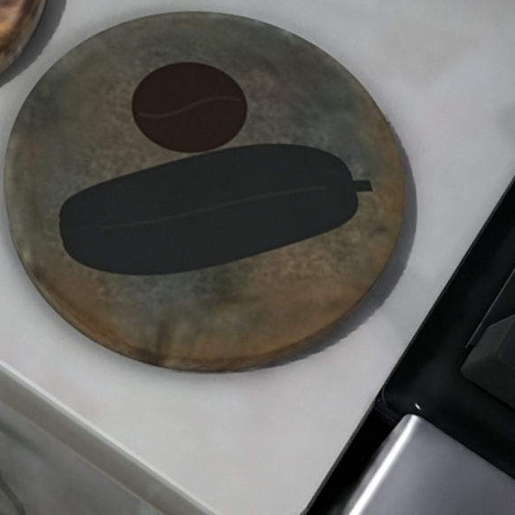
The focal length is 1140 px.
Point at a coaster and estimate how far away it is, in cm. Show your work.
Location: (192, 147)
Edges: (4, 191), (405, 191)
Size in pixels = 405 − 4 = 401 px
Real size ≈ 9.7 cm
Depth = focal length × real size / size in pixels = 1140 × 9.7 / 401 = 27.6 cm
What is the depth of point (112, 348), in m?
0.264
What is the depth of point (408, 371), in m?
0.269
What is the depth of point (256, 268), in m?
0.269
